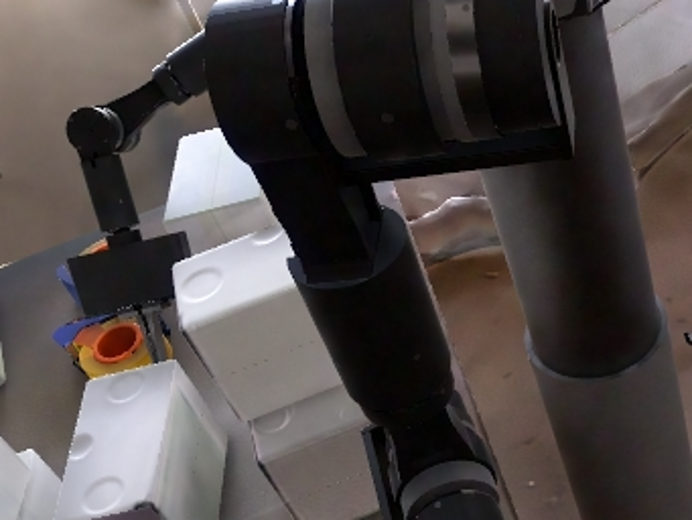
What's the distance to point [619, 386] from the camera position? 4.1 feet.
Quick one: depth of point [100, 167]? 4.5 feet.
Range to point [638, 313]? 3.9 feet.
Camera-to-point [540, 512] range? 6.9 feet.
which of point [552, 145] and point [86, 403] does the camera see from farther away Point [86, 403].
